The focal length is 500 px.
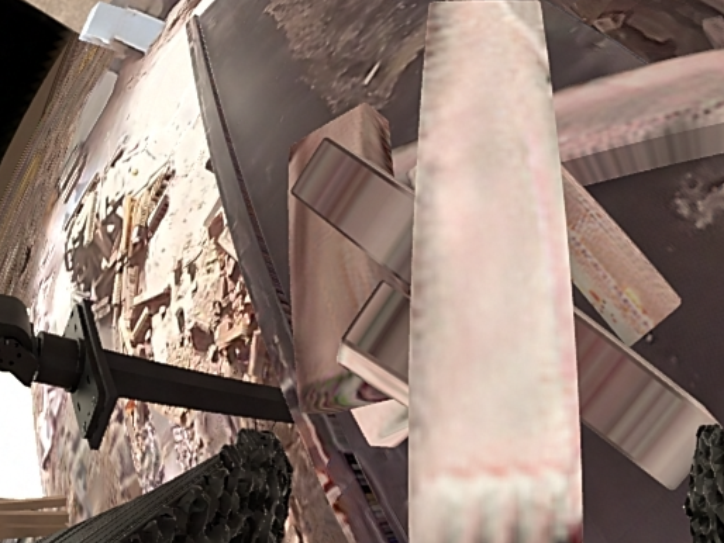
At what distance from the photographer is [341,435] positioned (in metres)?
0.292

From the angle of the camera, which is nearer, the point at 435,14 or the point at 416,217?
the point at 416,217

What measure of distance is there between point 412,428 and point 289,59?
0.455m

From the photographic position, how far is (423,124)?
0.178 m

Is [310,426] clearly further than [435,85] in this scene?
Yes

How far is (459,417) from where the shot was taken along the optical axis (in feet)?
0.446

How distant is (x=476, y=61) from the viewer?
18.5cm

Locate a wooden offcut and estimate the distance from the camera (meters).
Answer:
[488,165], 0.165 meters

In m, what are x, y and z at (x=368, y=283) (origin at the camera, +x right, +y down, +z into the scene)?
(0.003, 0.006, 0.246)

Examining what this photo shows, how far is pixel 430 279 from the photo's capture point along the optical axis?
0.505 feet

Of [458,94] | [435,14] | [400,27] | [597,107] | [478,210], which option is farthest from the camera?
[400,27]

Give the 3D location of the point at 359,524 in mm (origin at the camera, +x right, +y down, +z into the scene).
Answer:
(-7, 141, 260)

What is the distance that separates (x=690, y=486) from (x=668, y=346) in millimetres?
140

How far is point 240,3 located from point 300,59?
300mm

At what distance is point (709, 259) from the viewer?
0.193 metres

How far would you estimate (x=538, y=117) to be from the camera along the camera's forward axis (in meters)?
0.168

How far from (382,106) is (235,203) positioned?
0.158m

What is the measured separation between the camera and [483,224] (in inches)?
6.17
